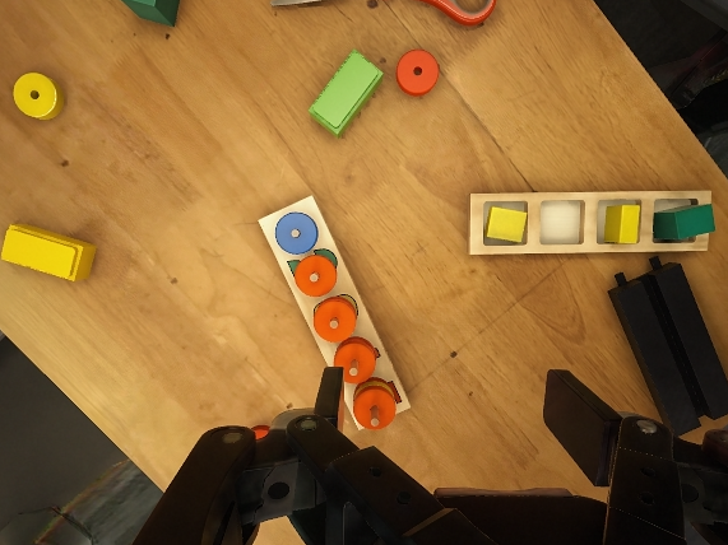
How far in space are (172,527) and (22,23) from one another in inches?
18.50

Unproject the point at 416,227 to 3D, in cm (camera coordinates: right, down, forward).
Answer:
(4.8, -4.1, 38.9)

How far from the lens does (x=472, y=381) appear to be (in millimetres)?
404

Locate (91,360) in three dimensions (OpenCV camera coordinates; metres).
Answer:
(-0.254, 0.082, 0.403)

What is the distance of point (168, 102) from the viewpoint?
1.241 feet

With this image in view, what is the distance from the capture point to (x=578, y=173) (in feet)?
1.257

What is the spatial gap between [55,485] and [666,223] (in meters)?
1.701

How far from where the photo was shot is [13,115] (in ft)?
1.246

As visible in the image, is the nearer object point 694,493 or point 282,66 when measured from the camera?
point 694,493

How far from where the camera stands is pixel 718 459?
0.105 m

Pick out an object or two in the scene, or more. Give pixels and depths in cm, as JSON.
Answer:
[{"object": "orange ring", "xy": [304, 268], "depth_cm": 37.0}, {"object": "green toy brick", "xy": [337, 111], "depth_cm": 35.4}, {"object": "yellow block", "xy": [45, 250], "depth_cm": 36.8}, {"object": "black slab", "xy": [682, 383], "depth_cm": 38.7}, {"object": "green block", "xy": [666, 227], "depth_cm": 36.5}]

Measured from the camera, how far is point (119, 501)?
1.342 meters

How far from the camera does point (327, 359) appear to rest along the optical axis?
389 millimetres

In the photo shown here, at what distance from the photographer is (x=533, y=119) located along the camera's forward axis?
0.378 m

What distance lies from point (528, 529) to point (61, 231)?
44.2 centimetres

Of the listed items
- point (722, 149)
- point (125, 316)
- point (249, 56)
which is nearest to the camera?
point (249, 56)

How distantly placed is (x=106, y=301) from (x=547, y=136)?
42.8 cm

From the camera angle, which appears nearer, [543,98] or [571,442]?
[571,442]
